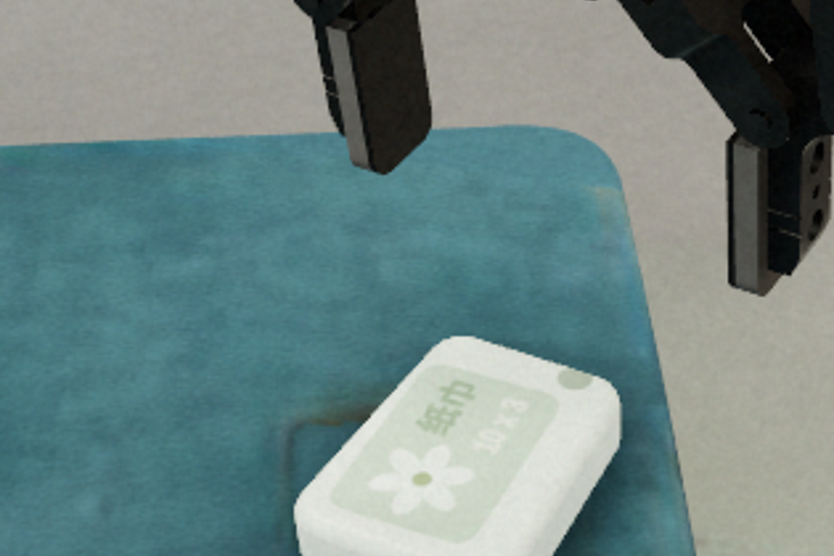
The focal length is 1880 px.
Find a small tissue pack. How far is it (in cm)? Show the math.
Location: (480, 435)
Opposite edges: (363, 423), (558, 542)
Size in pixels = √((558 − 363)² + (542 − 423)²) = 228 px
Physical size ≈ 5.7 cm
Depth = focal length × physical size ÷ size in pixels = 1880 × 5.7 ÷ 228 = 47.0 cm
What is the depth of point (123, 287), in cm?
53.2
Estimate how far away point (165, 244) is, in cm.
54.7
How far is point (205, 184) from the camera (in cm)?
57.0
